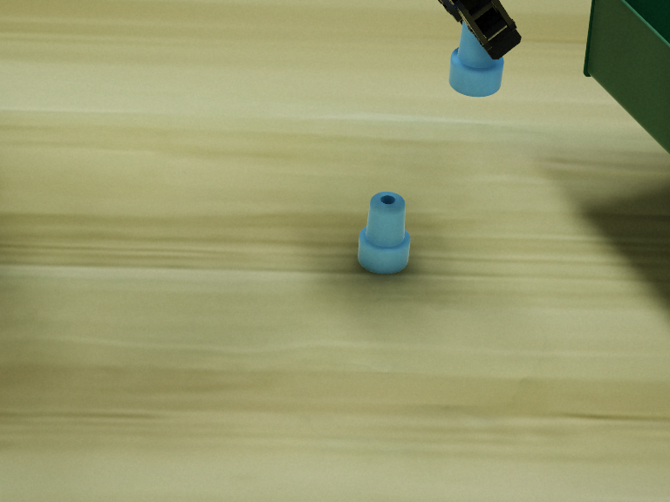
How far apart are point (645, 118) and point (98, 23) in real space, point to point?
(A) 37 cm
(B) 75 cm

(A)

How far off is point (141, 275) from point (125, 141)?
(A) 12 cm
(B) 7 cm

(A)

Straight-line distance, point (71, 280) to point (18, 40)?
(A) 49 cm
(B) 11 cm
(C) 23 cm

(C)

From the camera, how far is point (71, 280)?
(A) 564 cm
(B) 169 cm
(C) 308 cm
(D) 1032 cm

(B)

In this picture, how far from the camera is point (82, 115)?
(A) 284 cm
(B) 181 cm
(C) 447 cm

(B)

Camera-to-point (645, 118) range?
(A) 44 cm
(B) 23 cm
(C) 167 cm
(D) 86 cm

(C)

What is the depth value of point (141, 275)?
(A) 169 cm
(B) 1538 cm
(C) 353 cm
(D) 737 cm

(A)

